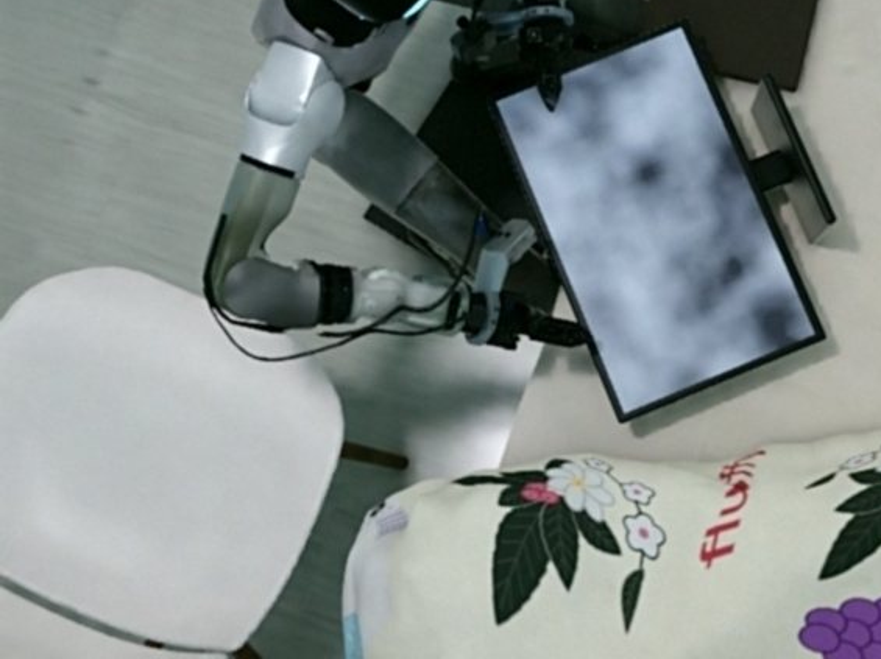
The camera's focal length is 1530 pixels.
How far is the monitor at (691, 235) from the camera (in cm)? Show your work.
Physical size ≈ 39.8 cm
Endpoints: (614, 46), (748, 372)
Size in the image = sqrt((748 - 614)^2 + (372 - 46)^2) = 352 px
Depth = focal length * physical size / size in the image = 1530 * 39.8 / 352 = 173.0 cm
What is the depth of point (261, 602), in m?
1.776
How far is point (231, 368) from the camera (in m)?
1.842
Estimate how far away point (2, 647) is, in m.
1.705
